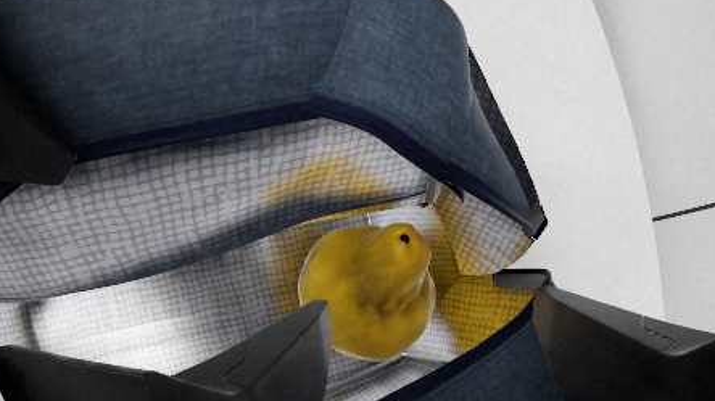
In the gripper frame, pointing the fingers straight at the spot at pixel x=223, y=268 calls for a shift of 105 millimetres left and 36 millimetres down.
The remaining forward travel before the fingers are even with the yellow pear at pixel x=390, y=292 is 68 millimetres.
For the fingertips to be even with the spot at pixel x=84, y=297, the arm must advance 74 millimetres.
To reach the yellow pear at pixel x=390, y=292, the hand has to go left.
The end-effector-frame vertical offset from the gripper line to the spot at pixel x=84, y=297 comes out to 43 millimetres down.
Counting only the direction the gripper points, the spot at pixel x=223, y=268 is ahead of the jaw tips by 113 millimetres.
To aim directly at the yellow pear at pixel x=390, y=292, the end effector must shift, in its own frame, down.
